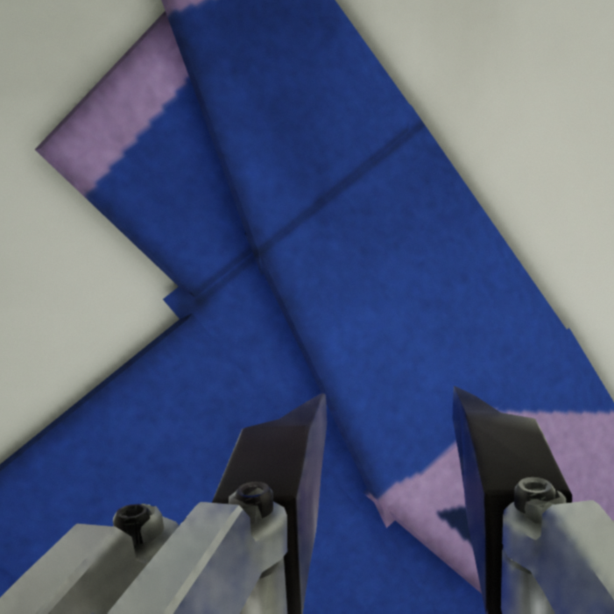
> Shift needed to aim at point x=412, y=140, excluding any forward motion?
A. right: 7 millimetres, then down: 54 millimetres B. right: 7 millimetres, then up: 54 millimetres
B
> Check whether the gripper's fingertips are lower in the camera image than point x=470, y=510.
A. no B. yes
A
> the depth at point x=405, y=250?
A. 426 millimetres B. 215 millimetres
B
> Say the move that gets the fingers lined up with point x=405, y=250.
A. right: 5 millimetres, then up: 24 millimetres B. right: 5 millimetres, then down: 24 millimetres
A
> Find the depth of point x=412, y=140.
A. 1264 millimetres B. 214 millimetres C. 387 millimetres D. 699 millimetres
B
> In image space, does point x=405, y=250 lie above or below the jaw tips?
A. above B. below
A
